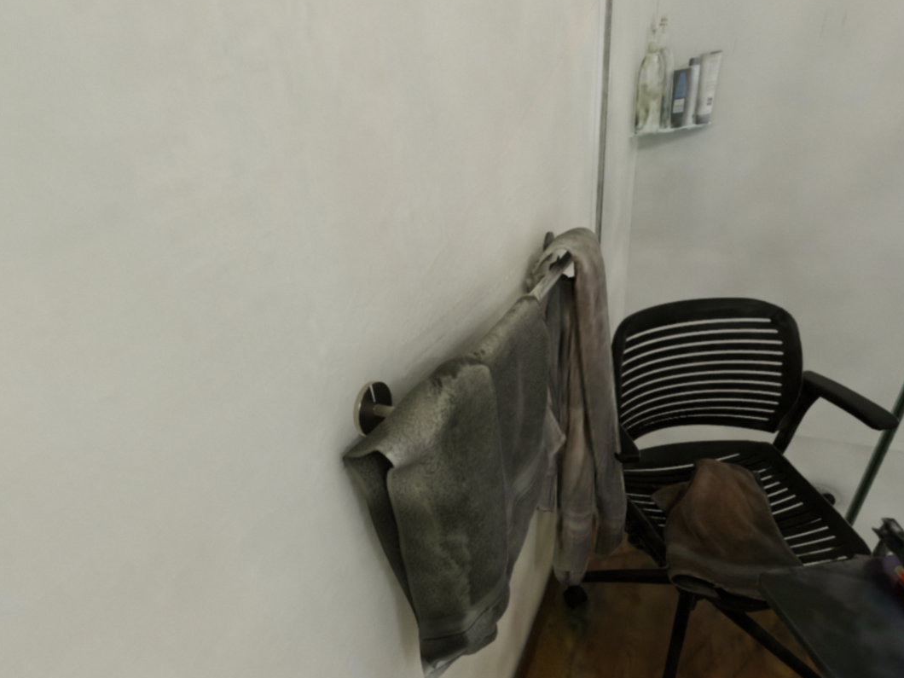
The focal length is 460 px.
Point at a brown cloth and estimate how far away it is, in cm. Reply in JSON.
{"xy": [721, 508], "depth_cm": 103.8}
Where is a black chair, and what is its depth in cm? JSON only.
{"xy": [639, 526], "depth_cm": 104.4}
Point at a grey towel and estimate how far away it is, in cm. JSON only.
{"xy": [446, 467], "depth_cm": 40.5}
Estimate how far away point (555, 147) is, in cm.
85.7
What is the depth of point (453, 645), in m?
0.491
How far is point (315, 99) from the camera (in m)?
0.339
